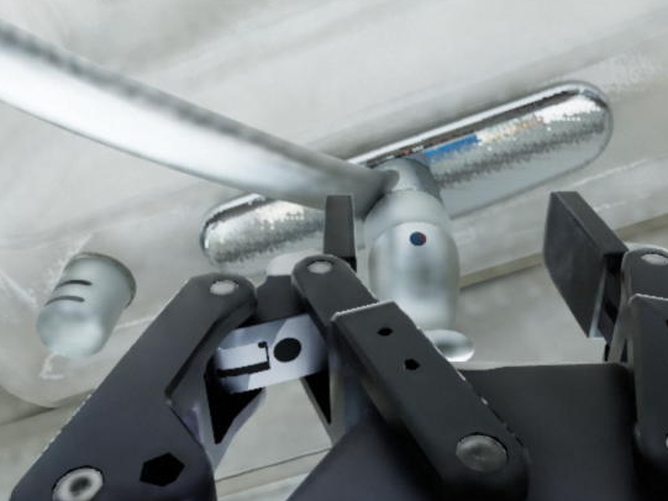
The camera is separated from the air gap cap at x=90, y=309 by 36.7 cm.
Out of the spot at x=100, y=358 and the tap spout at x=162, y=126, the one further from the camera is the spot at x=100, y=358.
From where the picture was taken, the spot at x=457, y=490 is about 7.1 cm away.
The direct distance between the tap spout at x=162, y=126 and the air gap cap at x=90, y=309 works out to 17.3 cm.
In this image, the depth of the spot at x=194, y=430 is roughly 10.5 cm.
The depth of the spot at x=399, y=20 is 47.1 cm.
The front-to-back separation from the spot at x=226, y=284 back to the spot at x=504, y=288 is 31.0 cm.
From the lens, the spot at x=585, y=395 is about 9.3 cm away.
